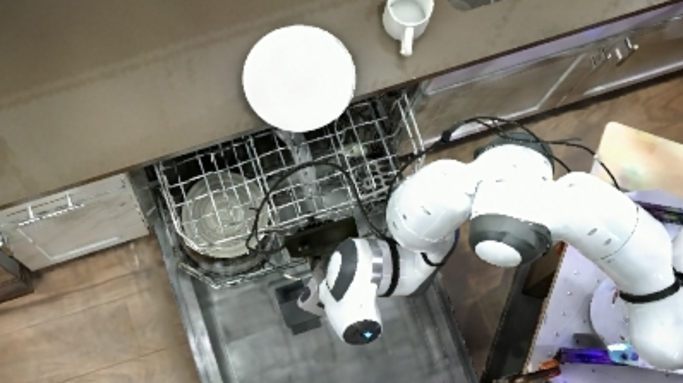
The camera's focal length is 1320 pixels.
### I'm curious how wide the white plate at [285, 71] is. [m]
0.20

